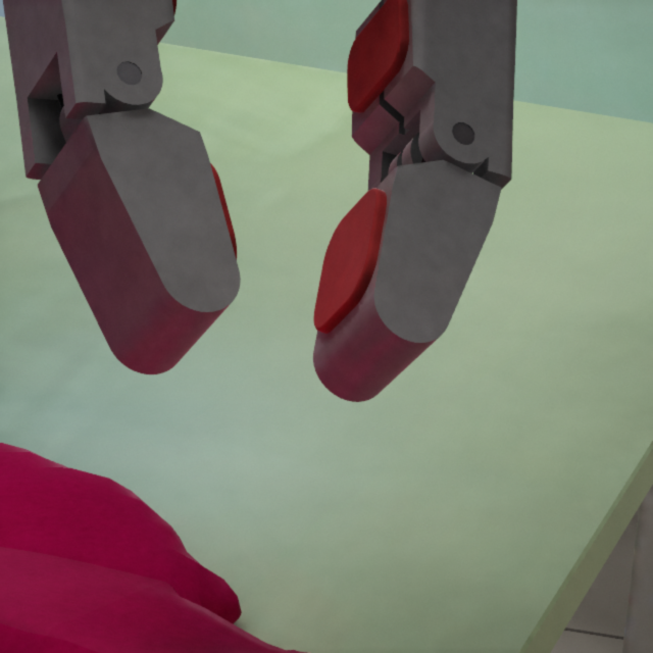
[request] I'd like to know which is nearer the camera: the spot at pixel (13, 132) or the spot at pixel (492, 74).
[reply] the spot at pixel (492, 74)
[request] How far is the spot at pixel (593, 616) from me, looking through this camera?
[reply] 232.8 cm
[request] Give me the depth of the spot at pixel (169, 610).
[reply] 65.4 cm
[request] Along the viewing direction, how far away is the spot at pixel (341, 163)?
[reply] 109.8 cm
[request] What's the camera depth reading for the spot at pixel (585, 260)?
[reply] 100.5 cm
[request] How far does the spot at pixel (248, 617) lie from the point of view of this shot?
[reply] 71.9 cm
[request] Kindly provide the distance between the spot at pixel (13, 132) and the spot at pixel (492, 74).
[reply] 51.5 cm
